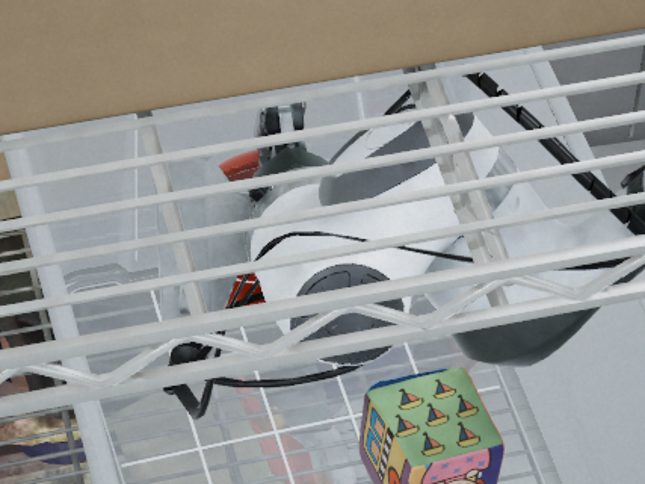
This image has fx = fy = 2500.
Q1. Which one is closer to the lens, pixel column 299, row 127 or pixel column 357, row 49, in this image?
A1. pixel column 357, row 49

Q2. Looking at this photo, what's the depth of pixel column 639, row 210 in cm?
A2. 155.2 centimeters

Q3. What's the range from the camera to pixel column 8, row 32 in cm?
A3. 91.2 centimeters

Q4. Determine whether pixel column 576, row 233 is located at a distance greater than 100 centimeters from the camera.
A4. yes

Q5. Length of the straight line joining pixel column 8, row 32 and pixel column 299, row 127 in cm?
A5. 84.1 centimeters

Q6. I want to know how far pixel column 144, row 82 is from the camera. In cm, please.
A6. 94.9 centimeters

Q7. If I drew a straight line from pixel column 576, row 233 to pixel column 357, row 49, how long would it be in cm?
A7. 64.7 centimeters

